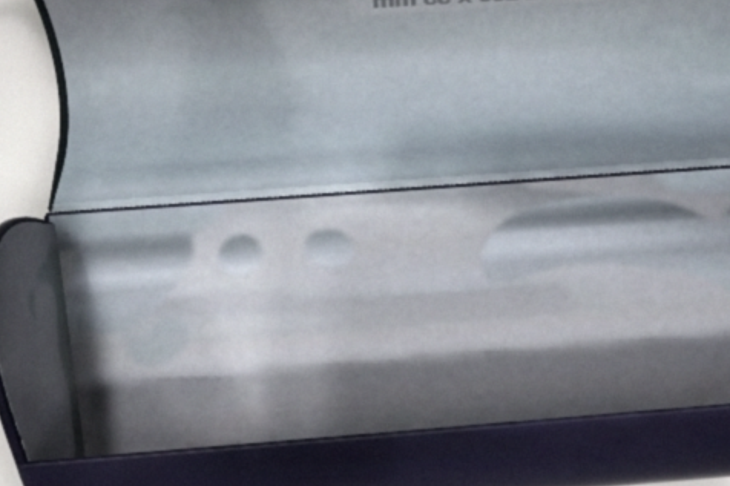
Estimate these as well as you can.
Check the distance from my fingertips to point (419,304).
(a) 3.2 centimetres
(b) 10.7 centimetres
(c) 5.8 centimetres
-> (b) 10.7 centimetres
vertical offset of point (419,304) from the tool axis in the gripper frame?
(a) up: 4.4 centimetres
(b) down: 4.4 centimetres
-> (b) down: 4.4 centimetres
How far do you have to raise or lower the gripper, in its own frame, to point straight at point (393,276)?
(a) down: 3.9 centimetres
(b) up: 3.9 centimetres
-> (a) down: 3.9 centimetres
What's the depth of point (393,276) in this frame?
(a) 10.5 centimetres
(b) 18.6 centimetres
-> (b) 18.6 centimetres
